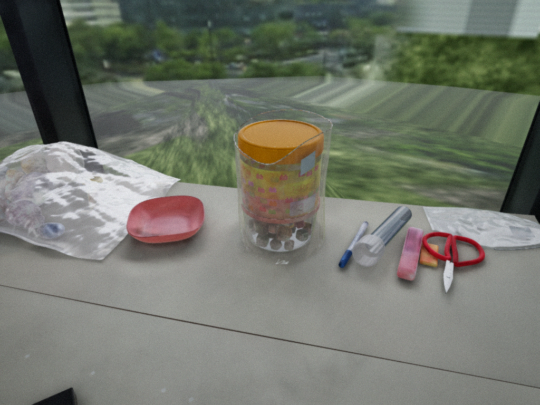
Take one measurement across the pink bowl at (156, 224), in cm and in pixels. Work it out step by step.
Real size ≈ 14.4 cm
Edges: (126, 223), (205, 215)
Apparent size = √((205 − 126)² + (223 − 215)²) = 79 px
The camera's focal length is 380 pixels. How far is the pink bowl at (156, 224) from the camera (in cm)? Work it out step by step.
Distance = focal length × real size ÷ apparent size = 380 × 14.4 ÷ 79 = 69.3 cm
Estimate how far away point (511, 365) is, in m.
0.468
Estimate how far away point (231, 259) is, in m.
0.651
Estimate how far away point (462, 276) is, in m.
0.609
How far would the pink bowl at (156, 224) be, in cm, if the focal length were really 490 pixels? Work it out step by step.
Distance = focal length × real size ÷ apparent size = 490 × 14.4 ÷ 79 = 89.3 cm
